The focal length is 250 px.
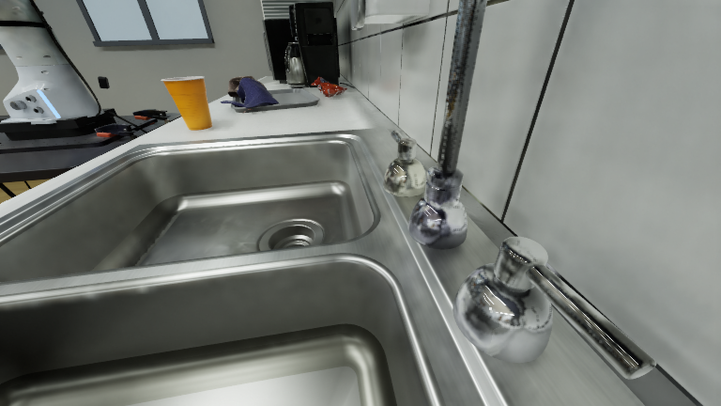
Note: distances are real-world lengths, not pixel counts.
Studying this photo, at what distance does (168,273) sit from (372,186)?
0.250 metres

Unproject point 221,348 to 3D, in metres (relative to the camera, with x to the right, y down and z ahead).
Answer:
(-0.150, 0.156, 0.272)

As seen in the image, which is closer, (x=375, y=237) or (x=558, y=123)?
(x=558, y=123)

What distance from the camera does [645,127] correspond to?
14.2 cm

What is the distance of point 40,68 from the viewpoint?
26.75 inches

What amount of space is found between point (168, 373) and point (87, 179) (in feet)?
1.143

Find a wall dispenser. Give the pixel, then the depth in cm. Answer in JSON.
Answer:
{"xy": [360, 9], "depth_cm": 39.9}

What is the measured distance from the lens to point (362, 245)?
0.255 meters

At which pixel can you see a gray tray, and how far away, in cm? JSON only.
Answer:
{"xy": [302, 100], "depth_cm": 100.7}

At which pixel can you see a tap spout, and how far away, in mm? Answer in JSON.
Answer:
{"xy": [459, 86], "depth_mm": 184}

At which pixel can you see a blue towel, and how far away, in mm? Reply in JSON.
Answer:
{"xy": [258, 96], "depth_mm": 828}

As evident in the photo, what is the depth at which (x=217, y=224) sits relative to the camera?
51.2 centimetres

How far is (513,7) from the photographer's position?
0.743 ft

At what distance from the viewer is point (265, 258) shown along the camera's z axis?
0.243m

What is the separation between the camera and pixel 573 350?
0.155 meters

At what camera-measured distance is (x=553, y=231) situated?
0.685 ft

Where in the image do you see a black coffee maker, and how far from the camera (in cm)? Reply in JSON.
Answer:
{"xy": [317, 34], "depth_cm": 124.7}

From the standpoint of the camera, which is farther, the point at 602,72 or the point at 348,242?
the point at 348,242

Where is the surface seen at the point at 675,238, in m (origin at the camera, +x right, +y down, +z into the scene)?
(0.167, 0.019, 0.134)

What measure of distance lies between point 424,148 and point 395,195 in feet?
0.596

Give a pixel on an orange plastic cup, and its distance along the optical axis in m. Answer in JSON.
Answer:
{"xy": [191, 89], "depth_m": 0.602}

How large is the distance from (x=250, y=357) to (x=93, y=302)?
149mm
